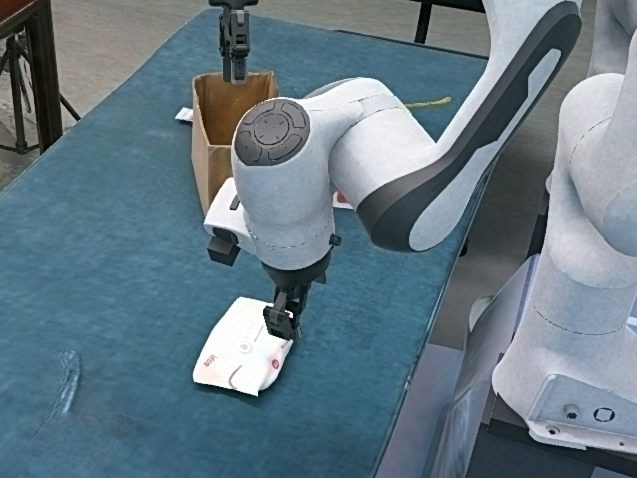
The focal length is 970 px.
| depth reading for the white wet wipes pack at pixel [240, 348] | 1.24 m |
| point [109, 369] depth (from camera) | 1.23 m |
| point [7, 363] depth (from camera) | 1.21 m |
